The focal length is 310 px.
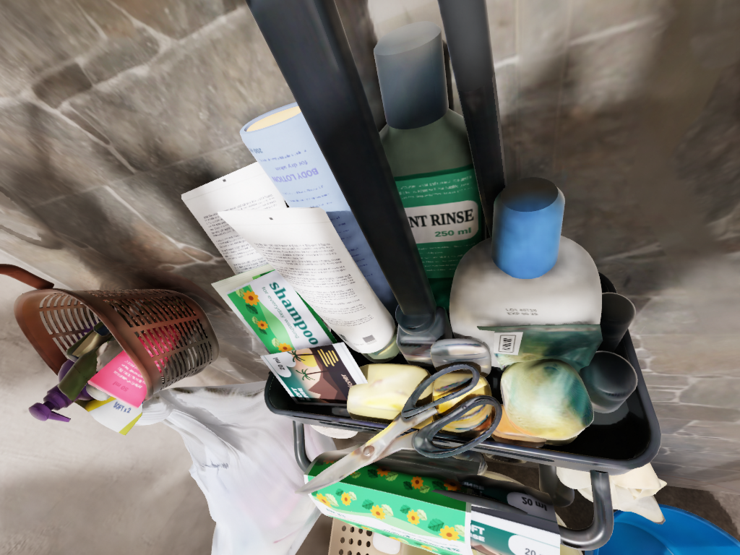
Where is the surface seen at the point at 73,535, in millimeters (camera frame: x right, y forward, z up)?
(-436, 450, -379)

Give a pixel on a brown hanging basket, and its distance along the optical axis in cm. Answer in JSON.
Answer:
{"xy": [42, 339], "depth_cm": 38.1}

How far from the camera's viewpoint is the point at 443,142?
0.16m

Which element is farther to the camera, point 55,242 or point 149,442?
point 149,442

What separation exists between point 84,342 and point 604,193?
512 millimetres

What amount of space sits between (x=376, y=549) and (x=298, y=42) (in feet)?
3.92

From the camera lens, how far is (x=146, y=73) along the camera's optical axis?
184 millimetres

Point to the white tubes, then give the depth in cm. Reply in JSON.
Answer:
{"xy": [314, 256], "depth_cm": 18.3}

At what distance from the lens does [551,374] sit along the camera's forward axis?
19.0 cm

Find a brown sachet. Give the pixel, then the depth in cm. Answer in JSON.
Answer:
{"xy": [331, 374], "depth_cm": 26.4}

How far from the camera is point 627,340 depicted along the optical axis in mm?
211

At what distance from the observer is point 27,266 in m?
0.43

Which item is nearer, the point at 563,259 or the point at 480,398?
the point at 563,259

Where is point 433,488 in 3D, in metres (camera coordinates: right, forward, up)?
(0.051, 0.242, -0.167)

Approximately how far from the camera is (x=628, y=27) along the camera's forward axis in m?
0.13

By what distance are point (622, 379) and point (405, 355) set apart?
147 mm

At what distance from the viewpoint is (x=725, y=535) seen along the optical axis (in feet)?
2.20

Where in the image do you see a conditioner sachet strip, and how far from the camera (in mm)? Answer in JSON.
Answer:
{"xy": [512, 535], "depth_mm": 212}

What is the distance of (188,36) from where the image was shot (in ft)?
0.54

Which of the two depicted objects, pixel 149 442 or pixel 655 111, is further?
pixel 149 442

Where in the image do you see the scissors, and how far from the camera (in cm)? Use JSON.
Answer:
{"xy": [373, 454], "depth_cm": 22.1}

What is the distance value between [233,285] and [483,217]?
19.4 cm
